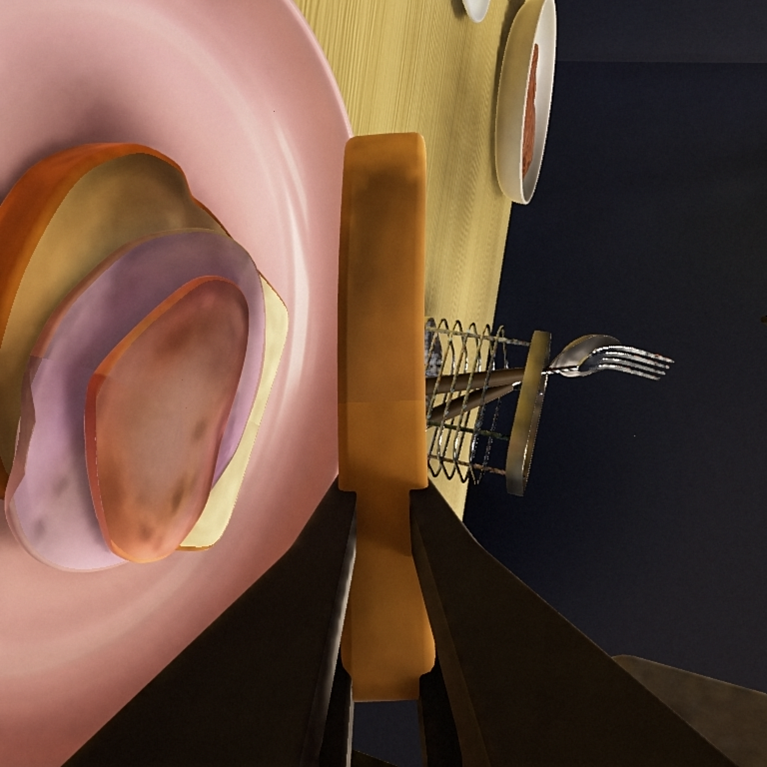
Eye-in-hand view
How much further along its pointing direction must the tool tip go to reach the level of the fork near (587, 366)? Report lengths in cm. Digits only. 27.4
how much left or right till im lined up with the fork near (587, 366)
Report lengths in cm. 15.0 to the right
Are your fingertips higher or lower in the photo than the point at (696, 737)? higher
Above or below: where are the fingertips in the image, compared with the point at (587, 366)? below
